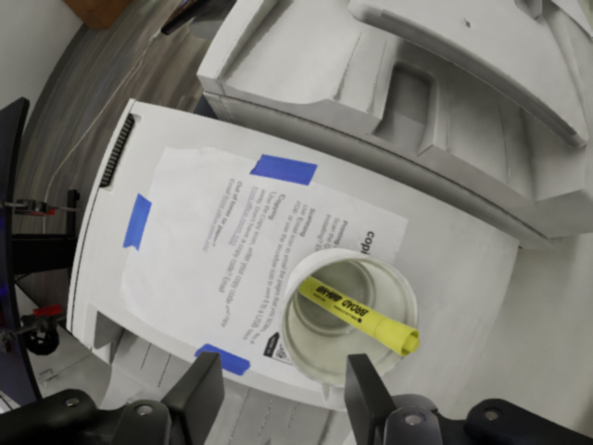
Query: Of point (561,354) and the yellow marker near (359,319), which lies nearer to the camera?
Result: yellow marker near (359,319)
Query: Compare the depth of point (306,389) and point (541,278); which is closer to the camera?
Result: point (306,389)
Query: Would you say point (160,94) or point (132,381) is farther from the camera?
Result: point (160,94)
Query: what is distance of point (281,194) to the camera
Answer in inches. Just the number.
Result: 10.5
